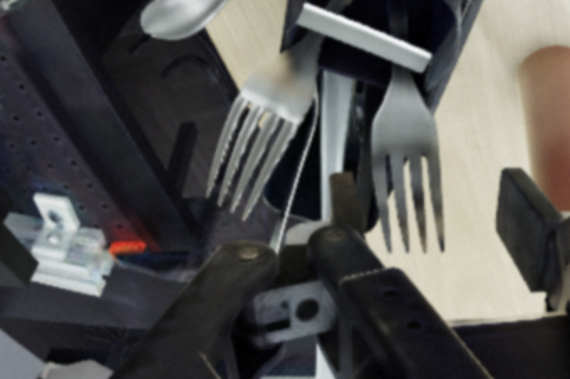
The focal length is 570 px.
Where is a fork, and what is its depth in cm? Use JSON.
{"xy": [414, 129], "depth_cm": 20.8}
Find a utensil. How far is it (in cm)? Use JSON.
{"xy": [180, 0], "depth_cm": 15.1}
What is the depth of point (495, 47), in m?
0.313
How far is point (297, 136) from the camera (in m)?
0.315
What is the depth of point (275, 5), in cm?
31.8
